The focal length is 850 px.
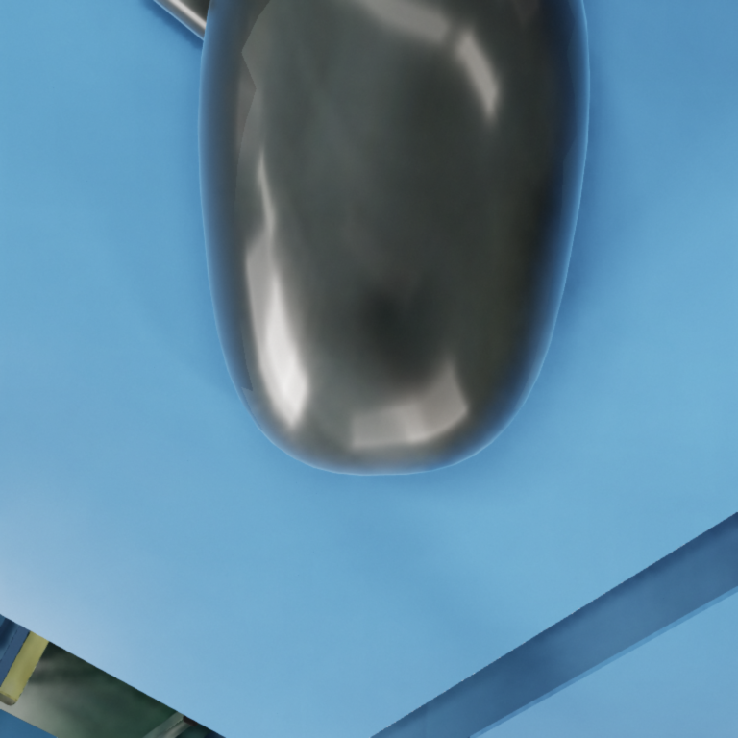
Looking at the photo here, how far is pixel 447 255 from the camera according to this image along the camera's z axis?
113mm

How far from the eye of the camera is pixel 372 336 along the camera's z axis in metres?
0.122

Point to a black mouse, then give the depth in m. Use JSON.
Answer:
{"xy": [358, 323], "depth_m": 0.120}

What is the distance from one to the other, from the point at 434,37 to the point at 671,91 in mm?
61

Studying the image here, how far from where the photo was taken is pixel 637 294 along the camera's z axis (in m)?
0.163

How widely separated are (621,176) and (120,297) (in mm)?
100

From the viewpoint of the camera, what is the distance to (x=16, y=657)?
1.163 meters

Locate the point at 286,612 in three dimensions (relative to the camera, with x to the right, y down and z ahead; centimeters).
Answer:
(-2.2, 6.4, 22.4)

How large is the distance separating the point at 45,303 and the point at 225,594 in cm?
9.1

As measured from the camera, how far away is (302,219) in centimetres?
11.1

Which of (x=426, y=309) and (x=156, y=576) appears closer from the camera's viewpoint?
(x=426, y=309)

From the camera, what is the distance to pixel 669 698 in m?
0.226

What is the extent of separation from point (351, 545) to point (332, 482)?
20 millimetres

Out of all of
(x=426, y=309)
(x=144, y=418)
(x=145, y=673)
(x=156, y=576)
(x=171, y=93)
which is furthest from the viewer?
(x=145, y=673)

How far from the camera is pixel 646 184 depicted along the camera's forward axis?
0.151 metres

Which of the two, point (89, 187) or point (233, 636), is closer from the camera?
point (89, 187)

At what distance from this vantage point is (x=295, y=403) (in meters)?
0.135

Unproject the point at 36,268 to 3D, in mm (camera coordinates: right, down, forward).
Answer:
(-67, -20, 173)
